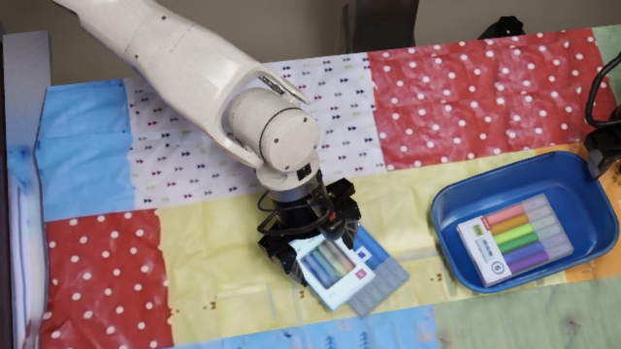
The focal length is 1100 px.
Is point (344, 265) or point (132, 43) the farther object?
point (344, 265)

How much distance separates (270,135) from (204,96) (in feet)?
0.300

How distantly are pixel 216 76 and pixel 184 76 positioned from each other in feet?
0.123

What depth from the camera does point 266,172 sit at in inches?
53.50

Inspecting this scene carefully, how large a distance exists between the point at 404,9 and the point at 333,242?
0.427 m

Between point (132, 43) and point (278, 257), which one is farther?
point (278, 257)

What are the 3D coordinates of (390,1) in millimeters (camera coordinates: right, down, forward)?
(124, -267, 1694)

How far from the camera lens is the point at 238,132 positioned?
4.320 ft

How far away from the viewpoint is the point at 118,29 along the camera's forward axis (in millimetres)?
1284

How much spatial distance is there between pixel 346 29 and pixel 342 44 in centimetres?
5.8

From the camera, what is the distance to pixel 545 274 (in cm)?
147.3

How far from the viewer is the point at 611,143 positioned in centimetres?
139.5

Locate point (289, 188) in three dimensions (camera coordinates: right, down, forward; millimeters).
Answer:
(-25, 17, 1338)

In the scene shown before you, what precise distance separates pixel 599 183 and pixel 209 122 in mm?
580

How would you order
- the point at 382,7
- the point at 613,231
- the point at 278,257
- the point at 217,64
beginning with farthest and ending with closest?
the point at 382,7 > the point at 613,231 > the point at 278,257 > the point at 217,64

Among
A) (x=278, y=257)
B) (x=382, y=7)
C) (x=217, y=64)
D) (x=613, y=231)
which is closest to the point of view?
(x=217, y=64)

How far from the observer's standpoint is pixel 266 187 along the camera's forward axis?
1353 mm

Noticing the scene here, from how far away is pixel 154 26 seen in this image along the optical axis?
1.283 meters

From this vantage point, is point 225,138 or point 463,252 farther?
point 463,252

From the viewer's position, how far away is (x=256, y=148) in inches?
50.85

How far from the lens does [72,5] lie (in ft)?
4.198

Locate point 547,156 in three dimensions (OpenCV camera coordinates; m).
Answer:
(0.335, -0.025, 1.551)
